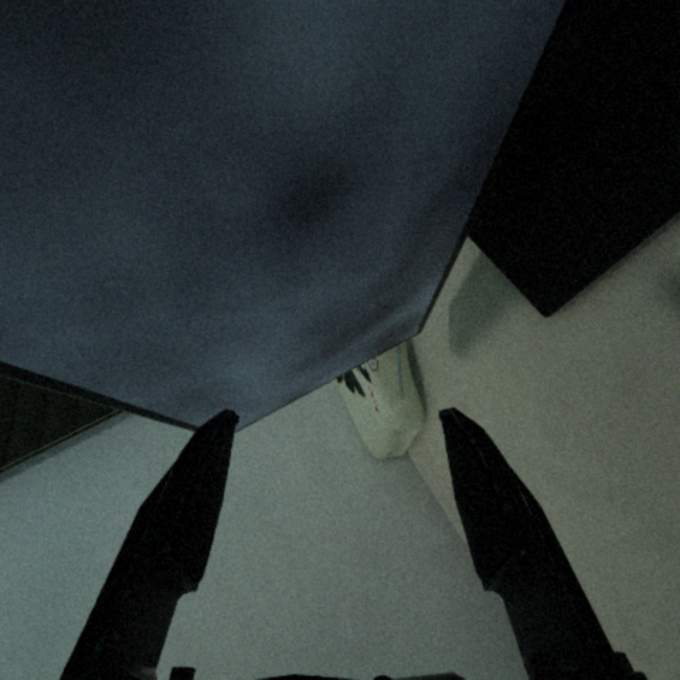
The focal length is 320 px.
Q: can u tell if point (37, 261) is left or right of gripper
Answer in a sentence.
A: From the hand's current position, point (37, 261) is to the left.
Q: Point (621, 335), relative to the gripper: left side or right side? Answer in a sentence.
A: To center on point (621, 335), the arm must translate right.
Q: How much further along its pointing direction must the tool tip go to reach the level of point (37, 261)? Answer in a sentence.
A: Only counting the approach direction, point (37, 261) is forward of the fingertip plane by 0.7 cm.
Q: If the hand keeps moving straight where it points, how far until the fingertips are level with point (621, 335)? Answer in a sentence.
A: Depth-wise, along the approach, point (621, 335) lies in front of the fingers by 8.5 cm.
